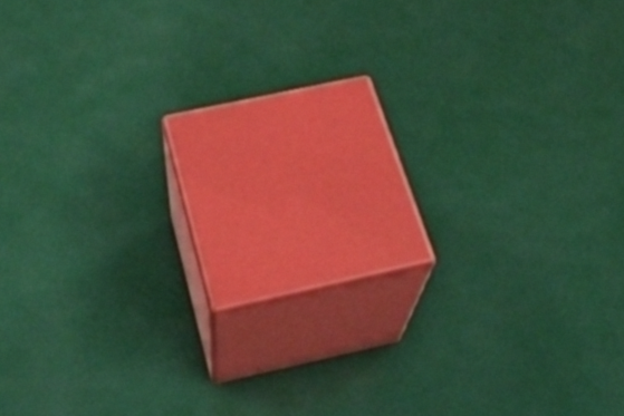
Input: I'm curious how wide the red block at pixel (352, 250) is. Measure in millimeters.
Output: About 40 millimetres across.
Input: How far away does the red block at pixel (352, 250) sit from the point where this was shot in millimeters?
Output: It's roughly 154 millimetres from the lens.
